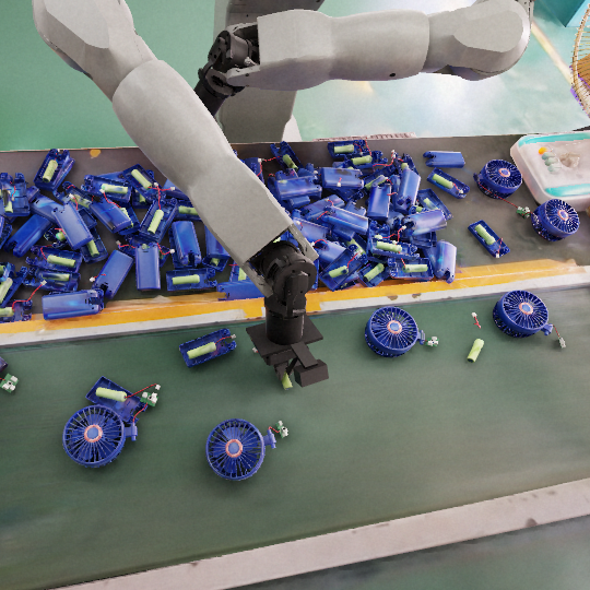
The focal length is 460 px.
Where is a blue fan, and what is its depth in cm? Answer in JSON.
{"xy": [101, 439], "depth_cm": 68.2}
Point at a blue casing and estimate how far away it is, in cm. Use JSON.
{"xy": [140, 176], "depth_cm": 92.0}
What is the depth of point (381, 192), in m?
0.972
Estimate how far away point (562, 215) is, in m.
0.973
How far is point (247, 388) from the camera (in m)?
0.775
